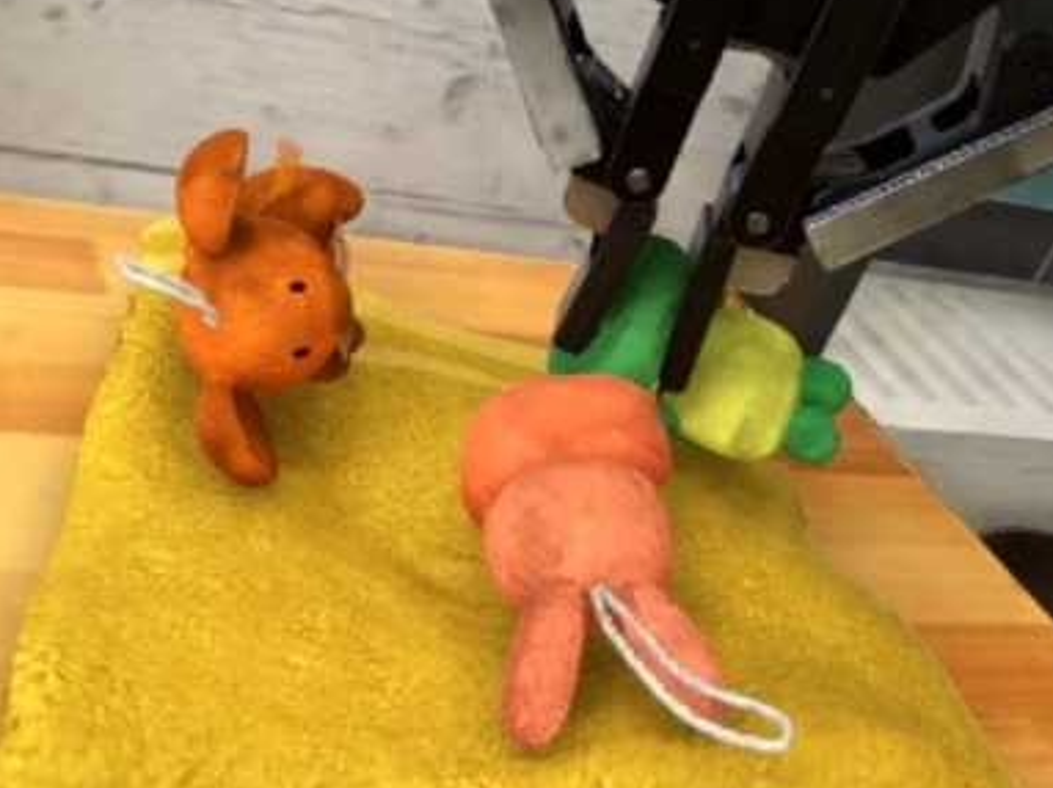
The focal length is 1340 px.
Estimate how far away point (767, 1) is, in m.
0.248
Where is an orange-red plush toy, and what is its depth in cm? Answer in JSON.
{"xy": [555, 458], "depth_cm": 24.5}
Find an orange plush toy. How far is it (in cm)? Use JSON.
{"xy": [238, 246], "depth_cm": 25.7}
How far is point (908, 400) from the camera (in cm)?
44.0
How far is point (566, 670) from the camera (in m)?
0.221
